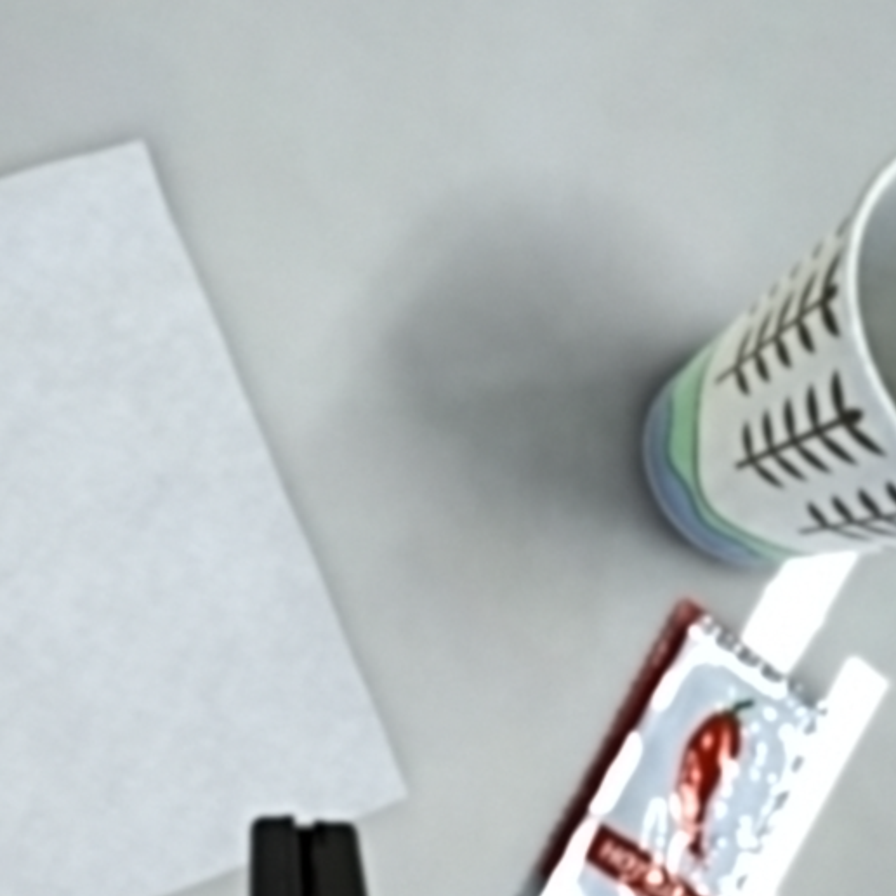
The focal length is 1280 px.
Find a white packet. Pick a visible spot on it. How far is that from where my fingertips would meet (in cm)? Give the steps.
Where the fingertips would meet: pixel (303, 892), depth ≈ 17.9 cm
White packet: pixel (657, 832), depth ≈ 32.2 cm
Ahead = object depth - fingertip depth = 32.2 - 17.9 = 14.3 cm
Right of the fingertips ≈ 9.4 cm
Down from the fingertips ≈ 3.6 cm
Distance = sqrt(ahead^2 + right^2 + down^2) = sqrt(14.3^2 + 9.4^2 + 3.6^2) = 17.5 cm
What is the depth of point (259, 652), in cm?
32.1
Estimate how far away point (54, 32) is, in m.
0.36
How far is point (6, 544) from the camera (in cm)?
31.6
